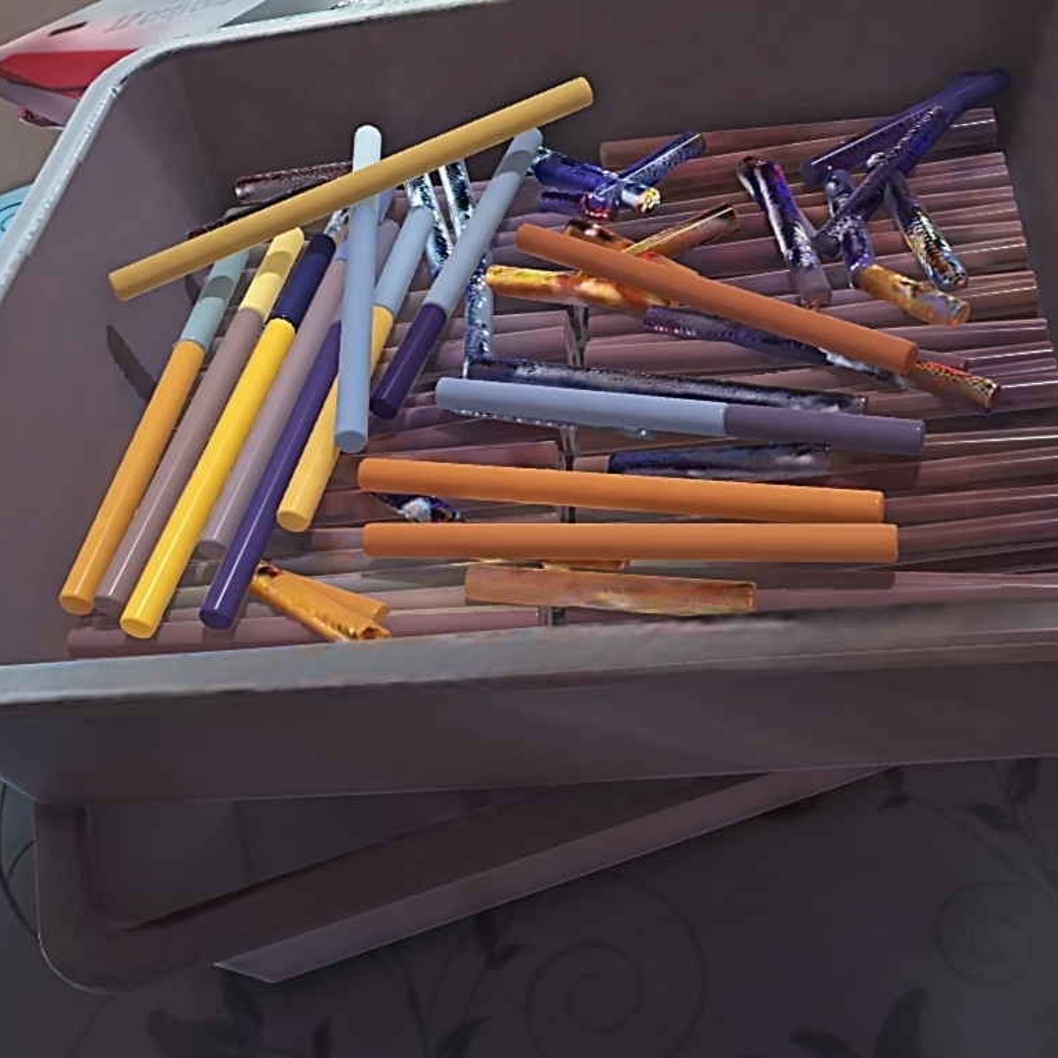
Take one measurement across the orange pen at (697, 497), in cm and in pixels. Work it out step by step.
True size: about 12.3 cm
Edge pixels: (358, 475), (882, 510)
Apparent size = sqrt((882 - 358)^2 + (510 - 475)^2) = 525 px
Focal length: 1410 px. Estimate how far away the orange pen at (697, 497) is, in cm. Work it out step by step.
Distance = focal length * true size / apparent size = 1410 * 12.3 / 525 = 33.0 cm
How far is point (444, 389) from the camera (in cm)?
35.4
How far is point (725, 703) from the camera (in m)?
0.27
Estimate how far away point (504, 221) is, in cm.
41.5
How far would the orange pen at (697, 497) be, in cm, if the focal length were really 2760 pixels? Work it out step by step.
Distance = focal length * true size / apparent size = 2760 * 12.3 / 525 = 64.7 cm
